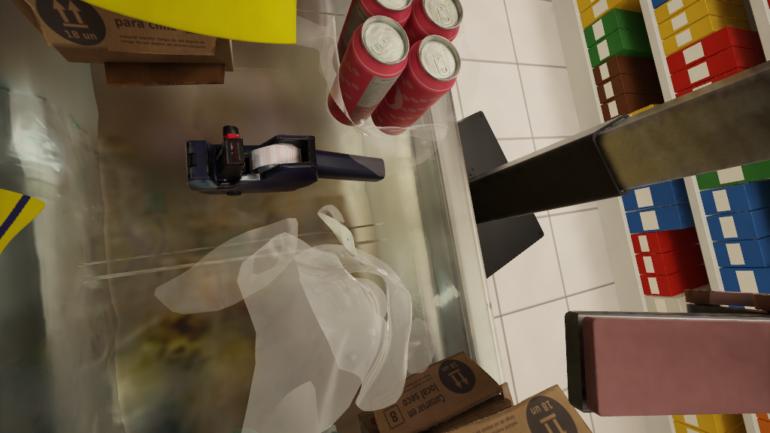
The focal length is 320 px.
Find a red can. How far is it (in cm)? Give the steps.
Pixel: (366, 74)
Edges: (342, 99), (398, 23)
Apparent size = sqrt((398 - 342)**2 + (99 - 23)**2) = 94 px
True size ~ 10.8 cm
Distance = focal length * true size / apparent size = 320 * 10.8 / 94 = 36.8 cm
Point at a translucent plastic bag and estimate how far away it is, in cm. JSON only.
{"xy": [316, 330], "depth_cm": 36.6}
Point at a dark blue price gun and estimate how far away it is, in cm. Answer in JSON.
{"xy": [261, 161], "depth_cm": 34.6}
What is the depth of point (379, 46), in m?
0.339
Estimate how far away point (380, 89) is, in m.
0.375
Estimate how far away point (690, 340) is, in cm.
7.2
